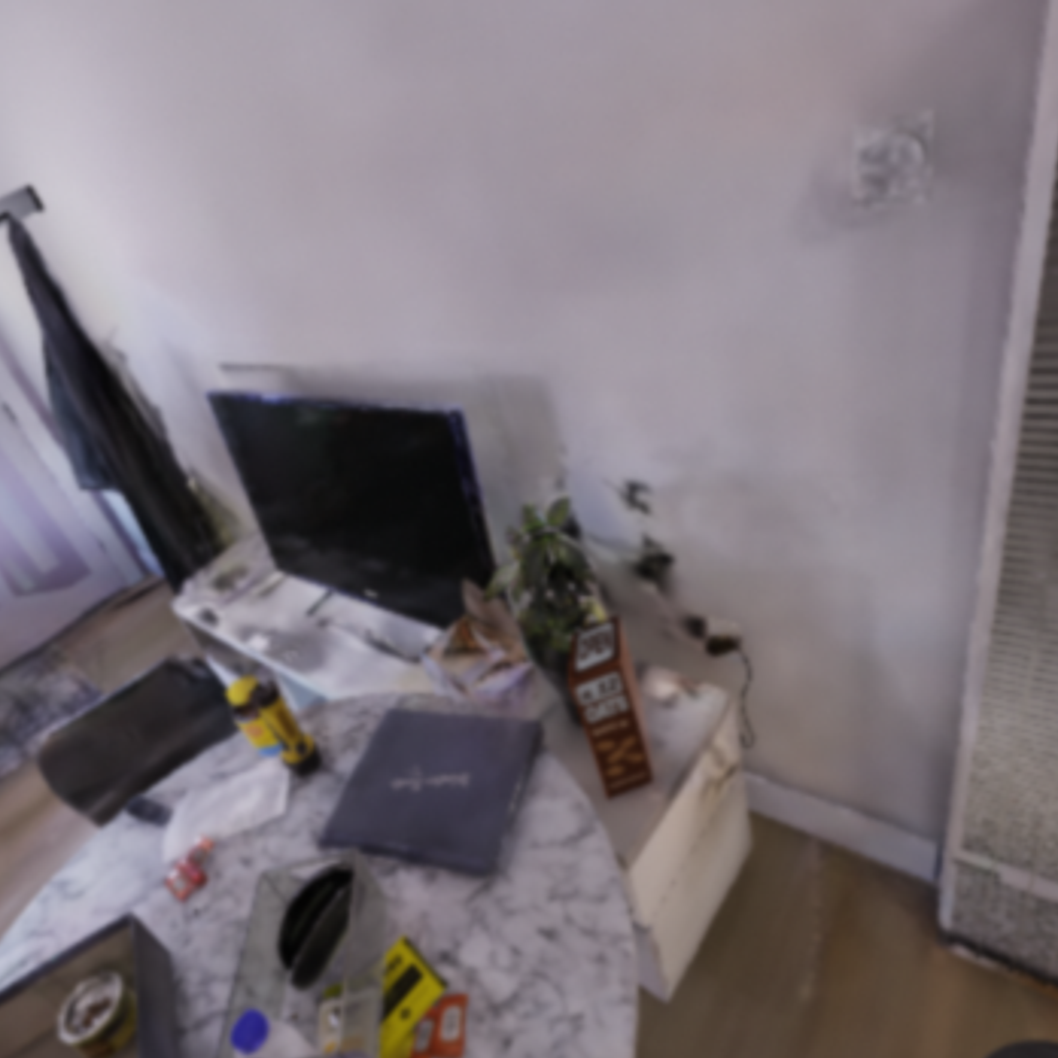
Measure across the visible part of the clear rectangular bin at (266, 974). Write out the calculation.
Actual size: about 19.0 cm
Edges: (237, 967), (382, 1001)
Apparent size = sqrt((382 - 237)^2 + (1001 - 967)^2) = 149 px
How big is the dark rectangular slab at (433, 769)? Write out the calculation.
Actual size: about 27.7 cm
Edges: (415, 866), (445, 711)
Apparent size = sqrt((445 - 415)^2 + (866 - 711)^2) = 158 px
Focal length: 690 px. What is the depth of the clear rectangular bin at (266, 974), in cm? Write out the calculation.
Distance = focal length * actual size / apparent size = 690 * 19.0 / 149 = 88.0 cm
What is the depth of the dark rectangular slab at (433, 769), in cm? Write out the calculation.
Distance = focal length * actual size / apparent size = 690 * 27.7 / 158 = 121.0 cm
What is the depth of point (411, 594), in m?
1.700
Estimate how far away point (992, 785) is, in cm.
116.2
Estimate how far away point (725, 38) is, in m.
0.903
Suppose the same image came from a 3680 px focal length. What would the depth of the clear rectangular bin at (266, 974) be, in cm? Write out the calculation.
Distance = focal length * actual size / apparent size = 3680 * 19.0 / 149 = 469.3 cm
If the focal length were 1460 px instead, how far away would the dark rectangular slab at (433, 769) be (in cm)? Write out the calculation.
Distance = focal length * actual size / apparent size = 1460 * 27.7 / 158 = 256.0 cm
